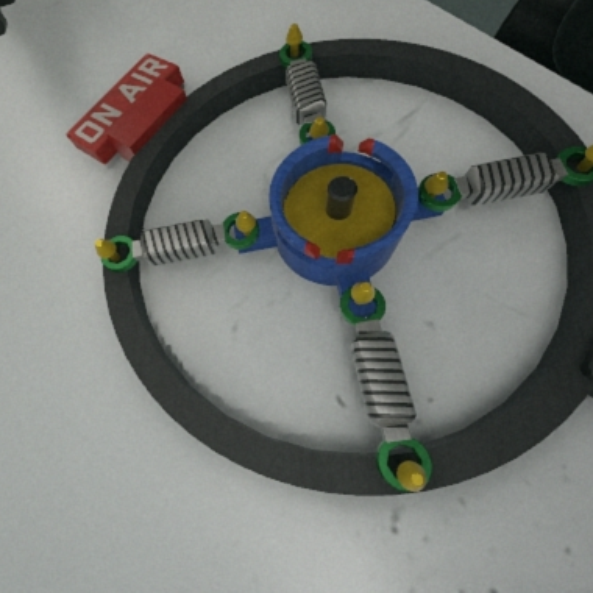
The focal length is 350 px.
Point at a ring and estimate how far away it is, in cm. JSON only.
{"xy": [592, 222], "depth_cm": 14.5}
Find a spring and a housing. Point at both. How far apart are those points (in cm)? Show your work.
Spring: pixel (379, 347), depth ≈ 13.2 cm
Housing: pixel (292, 167), depth ≈ 15.5 cm
Offset in the image plane ≈ 8.2 cm
Depth offset = 15.5 - 13.2 = 2.3 cm
Distance = sqrt(offset in the image plane^2 + depth offset^2) = sqrt(8.2^2 + 2.3^2) = 8.5 cm
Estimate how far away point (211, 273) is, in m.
0.177
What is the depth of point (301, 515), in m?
0.137
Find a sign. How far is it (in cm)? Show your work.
Location: (136, 83)
Edges: (82, 151), (172, 62)
Apparent size = sqrt((172 - 82)^2 + (151 - 62)^2) = 127 px
Physical size ≈ 7.6 cm
Depth = focal length * physical size / apparent size = 350 * 7.6 / 127 = 20.9 cm
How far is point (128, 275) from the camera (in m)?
0.167
